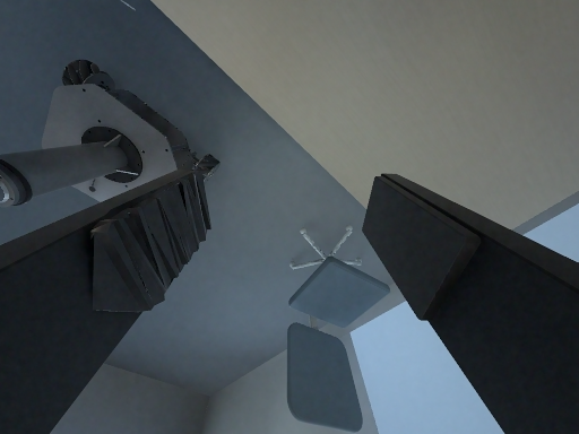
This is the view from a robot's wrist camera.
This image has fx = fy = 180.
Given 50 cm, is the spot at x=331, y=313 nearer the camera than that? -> no
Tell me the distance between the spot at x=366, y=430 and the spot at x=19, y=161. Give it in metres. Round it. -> Just about 2.16 m.
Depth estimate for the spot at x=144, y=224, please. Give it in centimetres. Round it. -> Around 5 cm.
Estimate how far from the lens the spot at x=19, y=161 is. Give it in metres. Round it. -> 0.52 m or so.
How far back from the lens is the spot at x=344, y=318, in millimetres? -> Depth: 1193 mm.
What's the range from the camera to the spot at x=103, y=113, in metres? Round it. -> I'd say 0.77 m.
